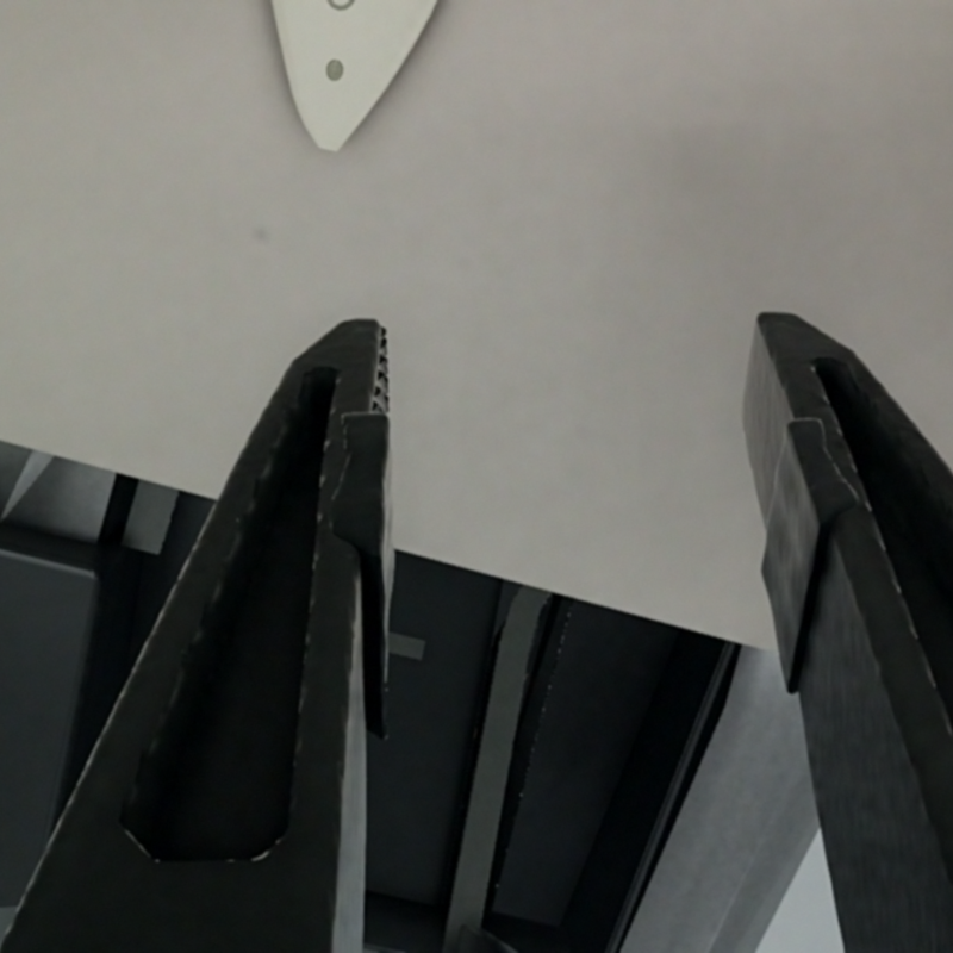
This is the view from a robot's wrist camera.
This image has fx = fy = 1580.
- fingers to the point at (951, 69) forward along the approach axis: 0.071 m.
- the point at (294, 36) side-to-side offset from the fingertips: 0.026 m to the left.
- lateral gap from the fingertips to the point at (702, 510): 0.022 m to the right.
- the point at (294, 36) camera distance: 0.176 m.
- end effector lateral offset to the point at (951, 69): 0.048 m to the right.
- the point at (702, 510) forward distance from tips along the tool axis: 0.052 m.
